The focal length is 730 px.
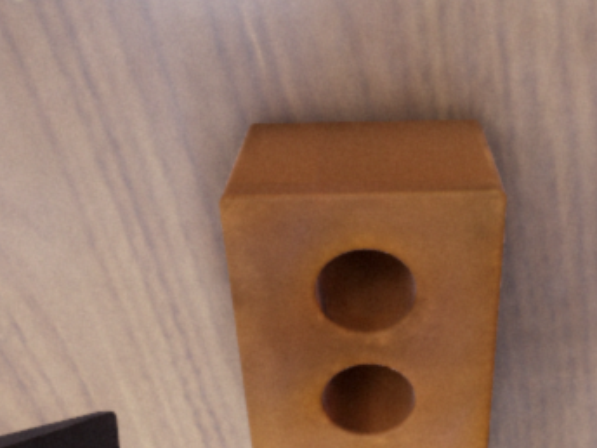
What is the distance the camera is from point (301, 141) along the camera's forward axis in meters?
0.16

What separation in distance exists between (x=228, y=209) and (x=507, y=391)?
0.361ft

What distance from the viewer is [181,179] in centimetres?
18.0

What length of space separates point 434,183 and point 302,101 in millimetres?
44

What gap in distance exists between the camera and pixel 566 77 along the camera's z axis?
0.520 ft

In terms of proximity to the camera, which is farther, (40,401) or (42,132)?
(40,401)

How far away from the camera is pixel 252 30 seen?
16.1 cm

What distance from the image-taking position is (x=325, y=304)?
0.502ft

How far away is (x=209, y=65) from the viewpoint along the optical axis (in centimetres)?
16.5

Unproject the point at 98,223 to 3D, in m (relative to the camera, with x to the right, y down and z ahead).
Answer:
(-0.049, 0.000, 0.188)

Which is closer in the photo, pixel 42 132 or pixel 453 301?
pixel 453 301

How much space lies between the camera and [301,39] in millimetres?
160

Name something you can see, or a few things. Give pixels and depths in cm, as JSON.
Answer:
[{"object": "brown block", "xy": [351, 283], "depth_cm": 16.6}]

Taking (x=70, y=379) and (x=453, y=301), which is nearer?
(x=453, y=301)

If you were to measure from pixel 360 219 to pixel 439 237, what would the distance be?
0.02 metres

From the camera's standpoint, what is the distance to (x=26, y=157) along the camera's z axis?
0.593 feet

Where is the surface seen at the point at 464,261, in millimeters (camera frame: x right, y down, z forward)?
(32, 7, 140)

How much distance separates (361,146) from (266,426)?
2.58 inches
